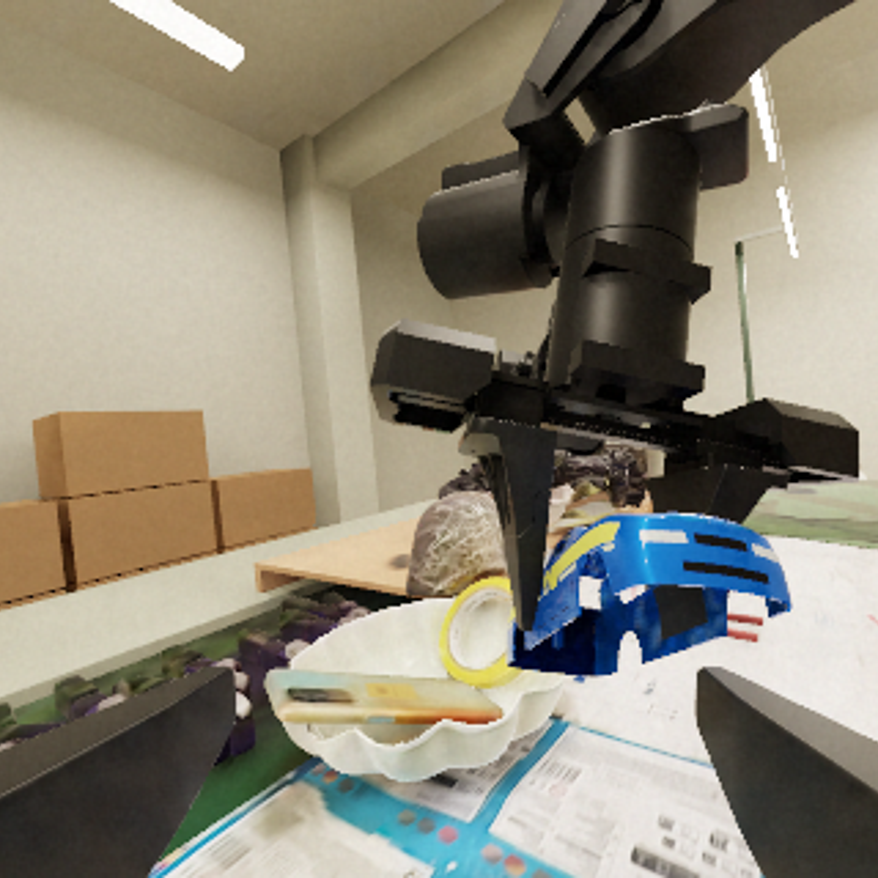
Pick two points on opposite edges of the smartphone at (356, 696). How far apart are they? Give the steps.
True span ≈ 16.1 cm
Edge pixels: (269, 696), (488, 696)
Span in pixels = 488 - 269 = 219 px
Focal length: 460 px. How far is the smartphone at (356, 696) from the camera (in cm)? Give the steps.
Depth = focal length * true span / span in pixels = 460 * 16.1 / 219 = 33.8 cm
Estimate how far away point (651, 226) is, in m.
0.18
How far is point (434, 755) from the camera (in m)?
0.28
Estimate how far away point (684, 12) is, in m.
0.17
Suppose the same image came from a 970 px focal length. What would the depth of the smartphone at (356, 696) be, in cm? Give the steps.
Depth = focal length * true span / span in pixels = 970 * 16.1 / 219 = 71.3 cm
